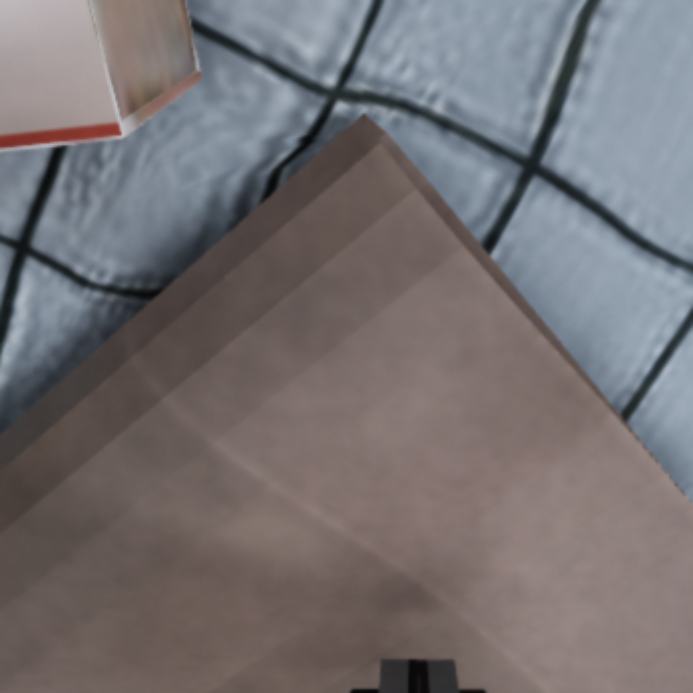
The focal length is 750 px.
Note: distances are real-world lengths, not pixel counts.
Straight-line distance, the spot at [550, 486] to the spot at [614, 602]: 3.6 cm.
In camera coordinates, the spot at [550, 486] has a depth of 13.7 cm.
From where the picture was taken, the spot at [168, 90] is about 10.3 cm away.
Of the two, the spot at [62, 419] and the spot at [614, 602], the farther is the spot at [614, 602].
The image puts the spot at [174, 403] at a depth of 12.0 cm.
